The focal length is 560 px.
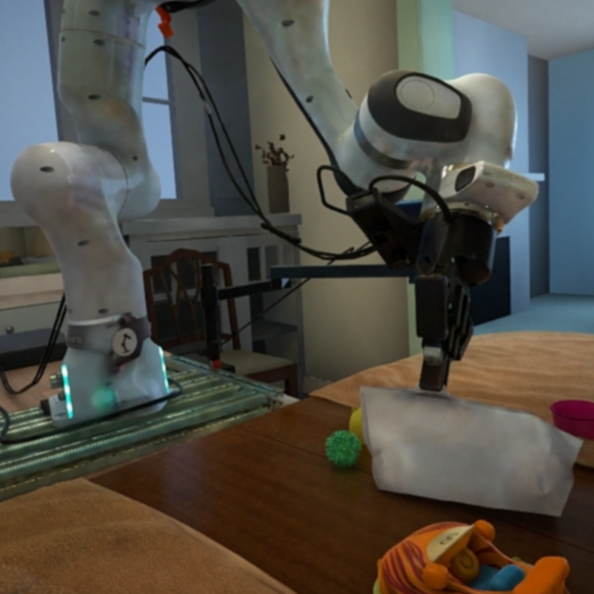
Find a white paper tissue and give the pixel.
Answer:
(439,455)

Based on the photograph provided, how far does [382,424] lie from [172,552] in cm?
22.3

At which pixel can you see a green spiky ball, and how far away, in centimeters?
[343, 440], 60.4 centimeters

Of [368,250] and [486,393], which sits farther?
[486,393]

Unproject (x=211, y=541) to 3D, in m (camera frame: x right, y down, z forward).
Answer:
(-0.072, 0.208, 0.476)

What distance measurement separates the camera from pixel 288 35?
0.654 m

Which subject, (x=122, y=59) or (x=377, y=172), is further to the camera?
(x=122, y=59)

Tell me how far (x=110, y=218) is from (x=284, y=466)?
39.7 cm

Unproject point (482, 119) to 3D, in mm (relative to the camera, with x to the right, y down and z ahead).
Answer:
(195, -187, 591)

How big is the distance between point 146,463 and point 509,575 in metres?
0.442

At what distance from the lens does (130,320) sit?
79.1cm

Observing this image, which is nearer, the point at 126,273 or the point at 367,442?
the point at 367,442

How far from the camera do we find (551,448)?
46.3cm

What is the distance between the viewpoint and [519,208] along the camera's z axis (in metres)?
0.543

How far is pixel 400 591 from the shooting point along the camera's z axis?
0.342m

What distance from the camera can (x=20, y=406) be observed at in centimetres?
106.8

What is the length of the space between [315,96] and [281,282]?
0.526 m

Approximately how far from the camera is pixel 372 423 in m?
0.554

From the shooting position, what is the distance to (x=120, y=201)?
77.6 centimetres
